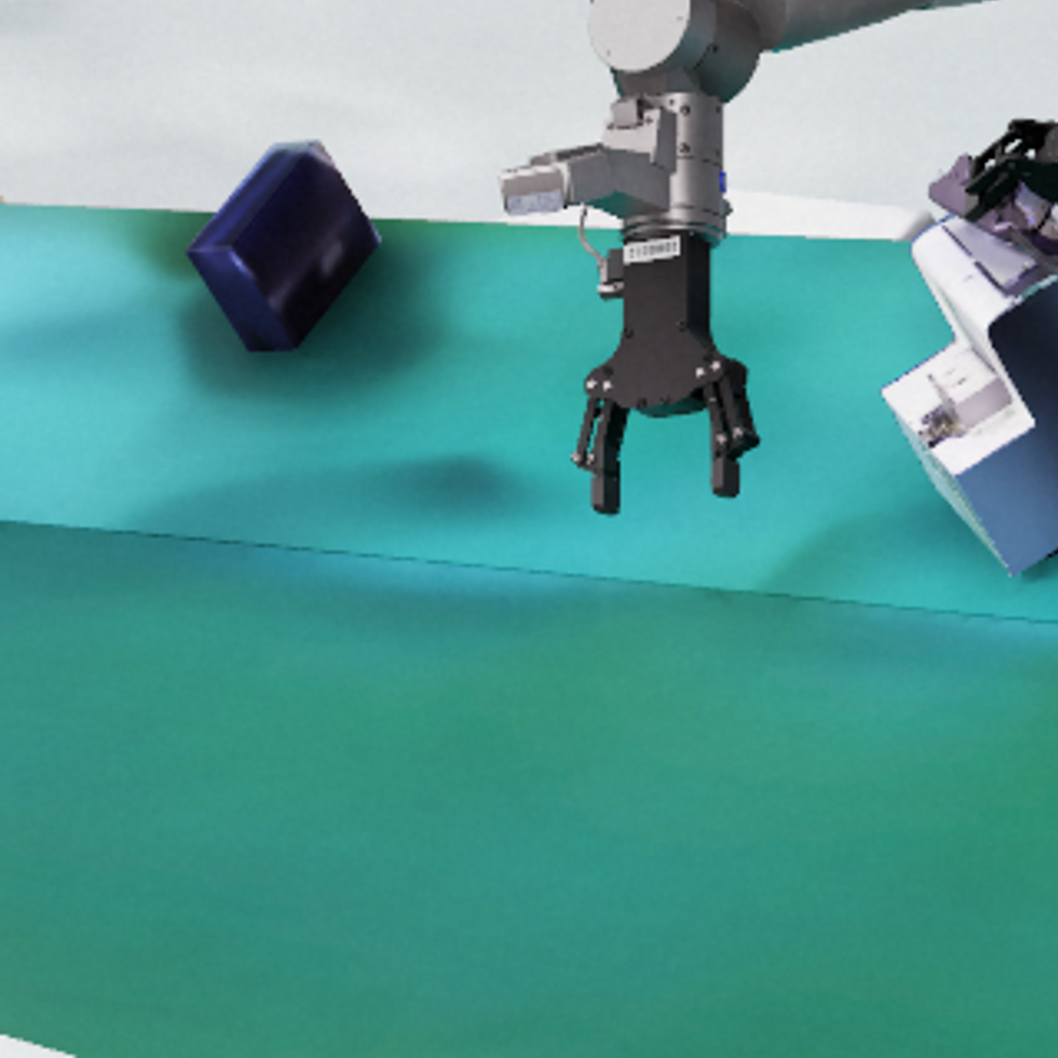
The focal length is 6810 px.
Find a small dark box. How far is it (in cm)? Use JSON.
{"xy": [306, 230], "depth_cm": 430.1}
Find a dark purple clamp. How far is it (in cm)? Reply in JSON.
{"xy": [1036, 233], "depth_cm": 354.7}
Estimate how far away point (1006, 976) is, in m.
3.43
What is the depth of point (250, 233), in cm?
426.2
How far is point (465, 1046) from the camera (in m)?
3.60
